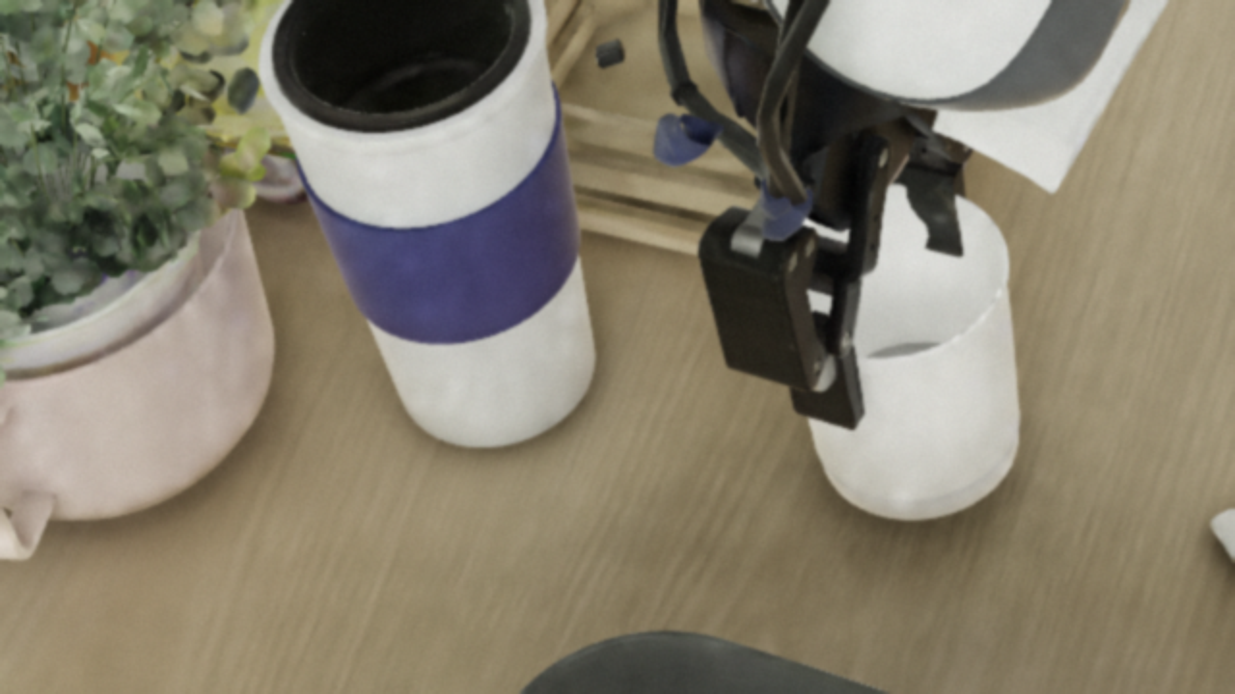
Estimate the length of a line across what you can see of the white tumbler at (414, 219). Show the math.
Actual span ≈ 8.1 cm
Opposite edges: (324, 234), (574, 194)
Span in the image = √((574 − 324)² + (234 − 194)²) = 253 px
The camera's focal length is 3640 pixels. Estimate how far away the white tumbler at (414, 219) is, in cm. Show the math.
Depth = focal length × actual span / span in the image = 3640 × 8.1 / 253 = 116.5 cm
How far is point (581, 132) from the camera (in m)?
1.23
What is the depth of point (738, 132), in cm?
96.8
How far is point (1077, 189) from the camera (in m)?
1.25
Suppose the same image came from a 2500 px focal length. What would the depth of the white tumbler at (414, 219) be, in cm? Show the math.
Depth = focal length × actual span / span in the image = 2500 × 8.1 / 253 = 80.0 cm
